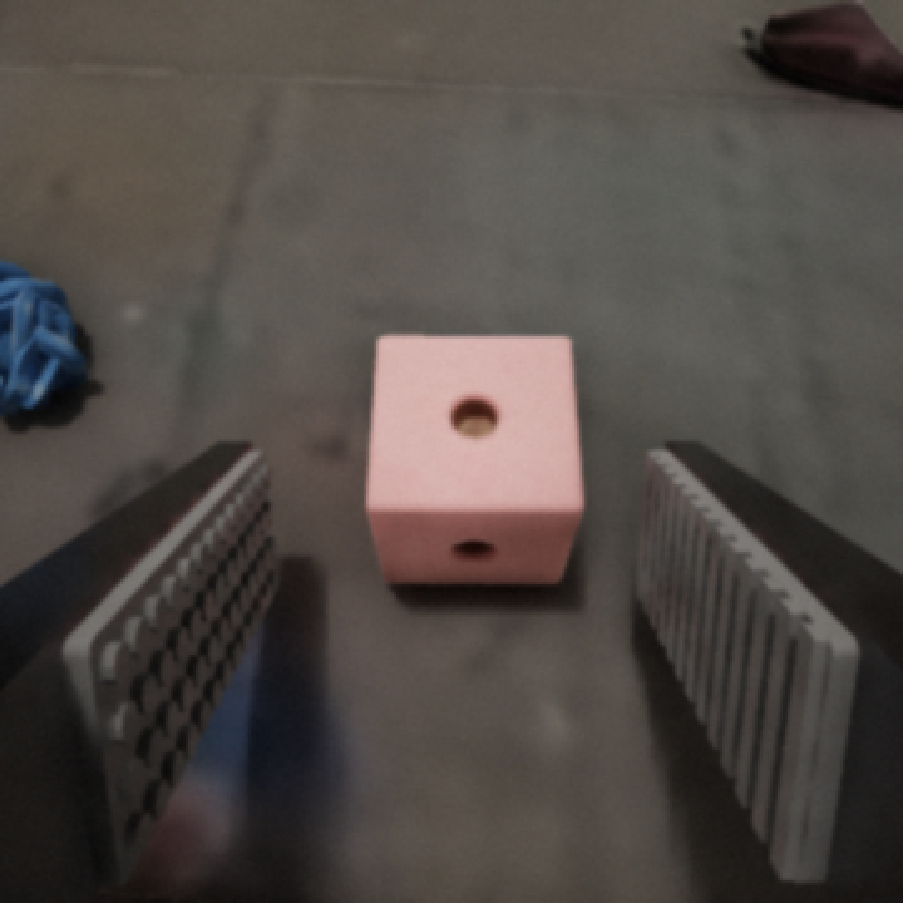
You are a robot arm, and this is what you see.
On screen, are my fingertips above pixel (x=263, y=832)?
yes
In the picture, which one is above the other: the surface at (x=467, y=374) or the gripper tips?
the surface at (x=467, y=374)
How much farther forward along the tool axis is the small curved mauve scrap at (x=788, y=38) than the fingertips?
approximately 4.2 inches
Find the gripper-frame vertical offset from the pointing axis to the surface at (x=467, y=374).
0.8 inches up
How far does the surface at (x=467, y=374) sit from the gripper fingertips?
approximately 0.8 inches
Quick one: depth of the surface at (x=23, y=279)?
approximately 5.6 inches
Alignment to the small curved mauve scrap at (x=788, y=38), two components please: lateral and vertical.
3.2 inches to the right, 3.4 inches up
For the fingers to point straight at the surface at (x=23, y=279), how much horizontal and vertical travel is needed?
3.1 inches to the left, 1.2 inches up
